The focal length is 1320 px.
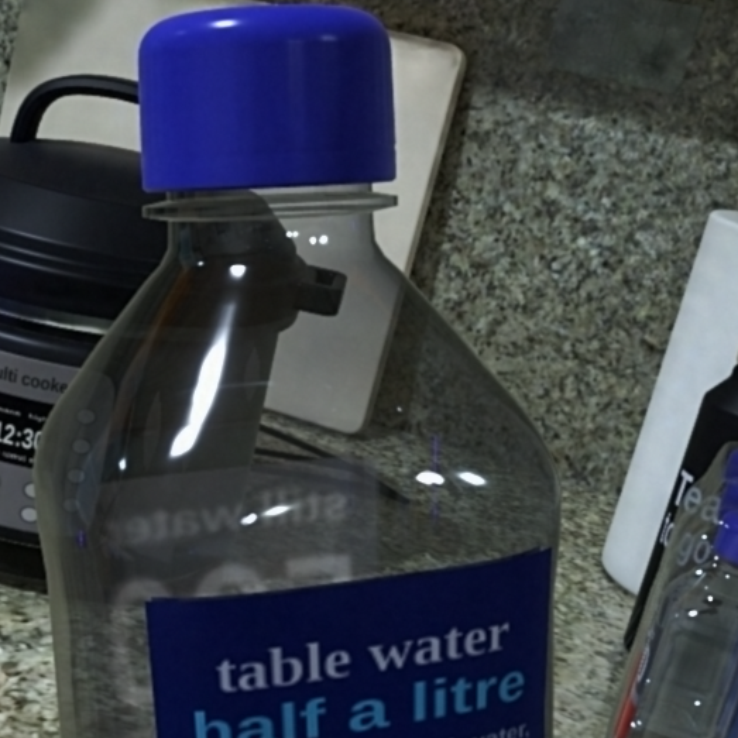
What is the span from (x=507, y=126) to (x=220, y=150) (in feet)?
3.541

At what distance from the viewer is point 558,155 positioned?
1.196 m

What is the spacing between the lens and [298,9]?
0.492ft

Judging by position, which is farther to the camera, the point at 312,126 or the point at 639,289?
the point at 639,289

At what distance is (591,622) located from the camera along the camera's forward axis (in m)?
0.954

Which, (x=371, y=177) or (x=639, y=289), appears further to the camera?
(x=639, y=289)

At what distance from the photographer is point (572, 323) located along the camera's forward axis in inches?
48.09

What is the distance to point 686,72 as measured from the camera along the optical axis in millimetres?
1155

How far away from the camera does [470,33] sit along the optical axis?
3.925 ft

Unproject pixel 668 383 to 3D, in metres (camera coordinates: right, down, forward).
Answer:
(0.222, 0.011, 1.006)

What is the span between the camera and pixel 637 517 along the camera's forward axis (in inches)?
40.11

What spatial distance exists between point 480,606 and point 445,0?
43.55 inches

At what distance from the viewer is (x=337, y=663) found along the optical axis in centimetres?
14.3

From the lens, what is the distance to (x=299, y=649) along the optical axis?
0.463ft

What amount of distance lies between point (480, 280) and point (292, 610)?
110.7 cm

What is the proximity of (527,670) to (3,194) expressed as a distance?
659mm

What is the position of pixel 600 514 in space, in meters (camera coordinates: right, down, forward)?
(0.204, 0.130, 1.185)

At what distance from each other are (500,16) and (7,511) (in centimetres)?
66.0

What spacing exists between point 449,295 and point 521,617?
1101mm

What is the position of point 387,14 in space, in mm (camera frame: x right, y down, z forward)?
(15, -316, 1213)
